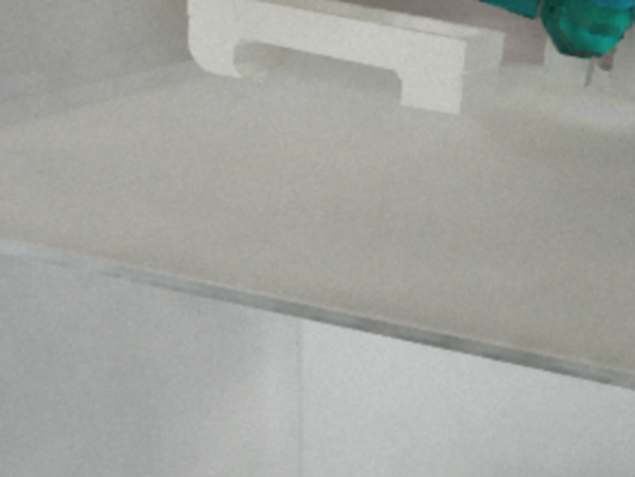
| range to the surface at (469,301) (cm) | 6.7 |
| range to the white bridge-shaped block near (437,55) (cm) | 11.0 |
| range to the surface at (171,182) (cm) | 8.8 |
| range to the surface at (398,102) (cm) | 11.4 |
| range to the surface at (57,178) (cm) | 8.9 |
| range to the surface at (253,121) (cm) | 10.6 |
